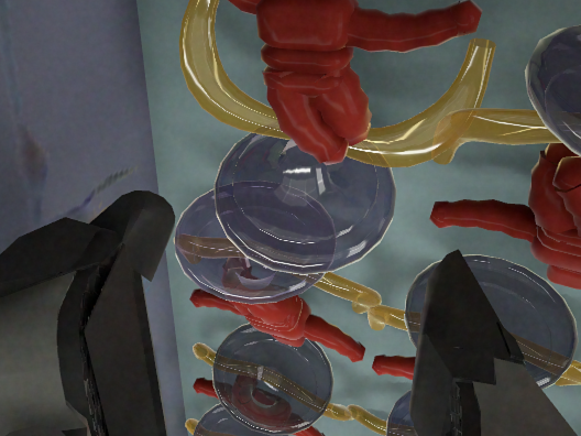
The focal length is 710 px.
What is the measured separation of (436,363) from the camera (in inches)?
4.26

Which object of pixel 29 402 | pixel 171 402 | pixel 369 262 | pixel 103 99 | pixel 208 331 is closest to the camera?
pixel 29 402

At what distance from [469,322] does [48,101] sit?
85mm

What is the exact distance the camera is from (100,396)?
0.303 feet

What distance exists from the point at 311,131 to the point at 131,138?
0.061 meters

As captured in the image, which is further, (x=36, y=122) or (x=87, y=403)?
(x=36, y=122)

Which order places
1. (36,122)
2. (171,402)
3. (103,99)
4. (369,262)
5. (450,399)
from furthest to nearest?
1. (171,402)
2. (369,262)
3. (103,99)
4. (36,122)
5. (450,399)

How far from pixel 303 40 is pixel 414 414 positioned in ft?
0.217

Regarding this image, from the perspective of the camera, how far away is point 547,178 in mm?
121

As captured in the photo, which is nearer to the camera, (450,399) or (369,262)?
(450,399)

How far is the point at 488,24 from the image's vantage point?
12.5cm

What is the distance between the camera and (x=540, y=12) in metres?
0.120

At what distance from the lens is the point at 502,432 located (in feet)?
0.315

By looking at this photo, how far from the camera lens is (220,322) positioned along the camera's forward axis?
24.3 cm

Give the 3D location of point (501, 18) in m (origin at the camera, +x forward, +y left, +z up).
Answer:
(0.124, -0.037, 0.035)

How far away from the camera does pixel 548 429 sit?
97 mm

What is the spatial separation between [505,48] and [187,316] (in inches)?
6.16

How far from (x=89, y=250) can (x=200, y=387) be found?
0.560ft

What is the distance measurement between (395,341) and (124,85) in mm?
112

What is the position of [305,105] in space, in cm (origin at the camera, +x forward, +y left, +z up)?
(12.4, -0.3, 2.0)

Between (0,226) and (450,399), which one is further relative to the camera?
(0,226)

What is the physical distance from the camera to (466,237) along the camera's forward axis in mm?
169

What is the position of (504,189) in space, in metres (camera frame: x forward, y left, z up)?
(0.153, -0.046, 0.006)
